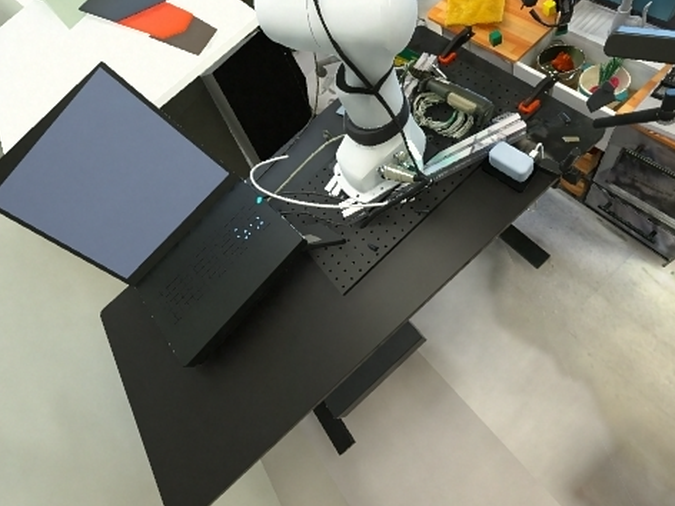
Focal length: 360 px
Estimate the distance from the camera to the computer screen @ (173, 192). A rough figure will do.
89 centimetres from the camera.
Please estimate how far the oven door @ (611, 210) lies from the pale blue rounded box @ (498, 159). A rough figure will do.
76 centimetres
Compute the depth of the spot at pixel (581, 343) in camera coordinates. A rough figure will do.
Approximately 114 centimetres.
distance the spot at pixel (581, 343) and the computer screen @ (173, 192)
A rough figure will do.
Close to 133 centimetres.
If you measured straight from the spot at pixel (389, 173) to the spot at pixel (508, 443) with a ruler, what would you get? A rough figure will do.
roughly 103 centimetres
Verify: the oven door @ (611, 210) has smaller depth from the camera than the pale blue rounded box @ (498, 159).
No
